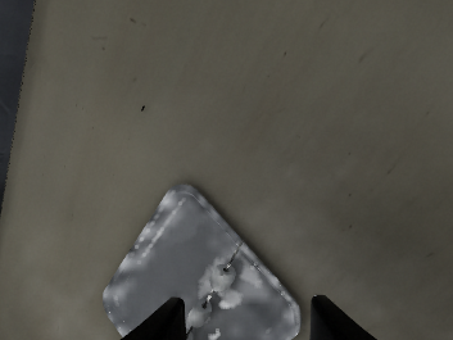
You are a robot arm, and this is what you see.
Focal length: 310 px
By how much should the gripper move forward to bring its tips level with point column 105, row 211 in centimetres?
29.4 cm along the approach axis.
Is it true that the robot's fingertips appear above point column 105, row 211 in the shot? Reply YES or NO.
NO.
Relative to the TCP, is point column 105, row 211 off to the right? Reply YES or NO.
NO.
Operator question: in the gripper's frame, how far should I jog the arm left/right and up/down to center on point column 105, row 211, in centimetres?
Shift 19.2 cm to the left and 4.2 cm down.
